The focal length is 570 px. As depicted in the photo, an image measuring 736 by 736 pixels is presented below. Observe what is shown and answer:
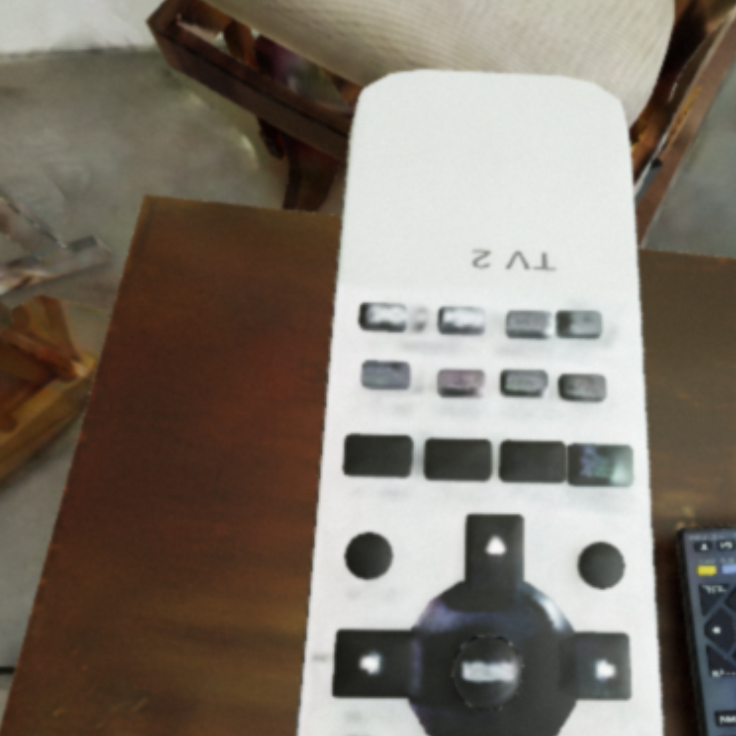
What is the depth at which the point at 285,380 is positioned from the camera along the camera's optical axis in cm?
27.0

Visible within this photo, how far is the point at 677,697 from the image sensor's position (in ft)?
0.62

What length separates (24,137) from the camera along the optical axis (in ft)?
3.82

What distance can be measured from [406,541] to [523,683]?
24 millimetres

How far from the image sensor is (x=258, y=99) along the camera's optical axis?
0.71 m

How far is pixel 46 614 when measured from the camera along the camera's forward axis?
24.7 centimetres

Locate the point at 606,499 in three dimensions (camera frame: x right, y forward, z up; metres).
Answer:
(0.033, 0.072, -0.019)

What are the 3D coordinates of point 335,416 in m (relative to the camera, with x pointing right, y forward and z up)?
(-0.003, 0.083, -0.008)

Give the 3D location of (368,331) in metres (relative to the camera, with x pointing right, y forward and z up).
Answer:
(0.002, 0.087, 0.004)

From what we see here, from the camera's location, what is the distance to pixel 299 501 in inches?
9.73

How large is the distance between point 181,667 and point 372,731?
0.633 ft

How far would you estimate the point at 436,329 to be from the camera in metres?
0.09

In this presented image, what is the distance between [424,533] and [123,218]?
3.574 feet

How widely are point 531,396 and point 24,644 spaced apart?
251 millimetres

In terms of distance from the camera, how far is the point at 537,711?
0.06 m

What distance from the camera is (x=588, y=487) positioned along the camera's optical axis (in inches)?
2.87

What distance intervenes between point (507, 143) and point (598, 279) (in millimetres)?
27
